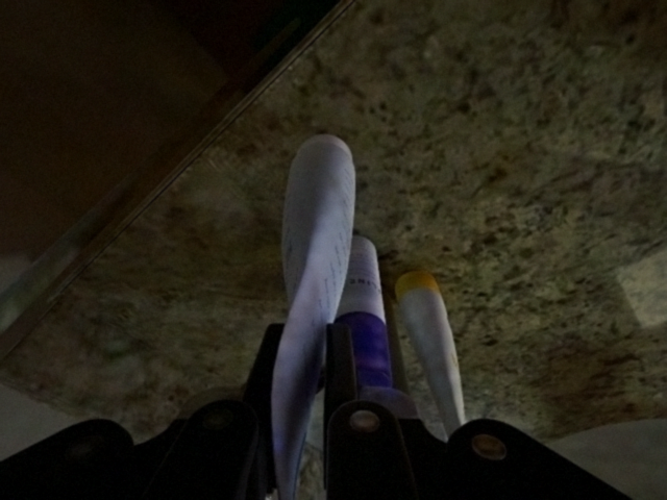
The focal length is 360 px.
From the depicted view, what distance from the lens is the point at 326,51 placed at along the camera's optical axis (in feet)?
0.676

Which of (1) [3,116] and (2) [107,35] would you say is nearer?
(1) [3,116]

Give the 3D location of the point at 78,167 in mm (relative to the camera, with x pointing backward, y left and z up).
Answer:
(-434, 310, 101)

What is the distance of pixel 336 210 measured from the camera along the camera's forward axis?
0.408ft

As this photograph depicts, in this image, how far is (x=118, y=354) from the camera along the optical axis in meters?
0.334

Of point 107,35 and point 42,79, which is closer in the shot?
point 42,79

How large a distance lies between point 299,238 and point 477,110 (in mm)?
178

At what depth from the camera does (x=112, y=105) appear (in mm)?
541

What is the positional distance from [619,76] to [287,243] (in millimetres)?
229

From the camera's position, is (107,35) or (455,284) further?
(107,35)

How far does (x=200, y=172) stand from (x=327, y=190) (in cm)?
15.4

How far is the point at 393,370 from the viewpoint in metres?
0.235

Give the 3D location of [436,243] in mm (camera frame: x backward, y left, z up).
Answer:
(-281, -81, 5)

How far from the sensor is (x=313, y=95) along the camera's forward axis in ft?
0.721

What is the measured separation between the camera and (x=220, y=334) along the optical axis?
1.142 ft

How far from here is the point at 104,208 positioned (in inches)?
12.56

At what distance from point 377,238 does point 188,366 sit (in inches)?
9.85

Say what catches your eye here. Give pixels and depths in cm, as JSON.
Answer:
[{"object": "white tube", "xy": [417, 321], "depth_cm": 24.7}]
